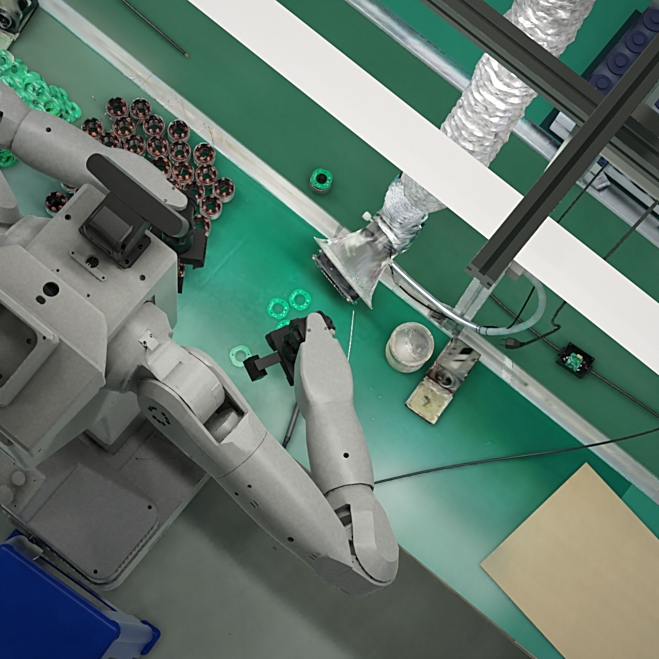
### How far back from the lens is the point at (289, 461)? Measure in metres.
2.27 meters.

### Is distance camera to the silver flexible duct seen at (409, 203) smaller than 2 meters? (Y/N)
N.

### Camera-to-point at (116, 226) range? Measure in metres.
2.09 meters.

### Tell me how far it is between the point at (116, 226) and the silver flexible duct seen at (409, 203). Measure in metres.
0.72 meters.

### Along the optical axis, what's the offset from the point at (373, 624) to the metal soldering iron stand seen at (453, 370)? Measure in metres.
-0.70 meters.

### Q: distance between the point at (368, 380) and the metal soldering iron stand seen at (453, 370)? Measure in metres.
0.17 meters.

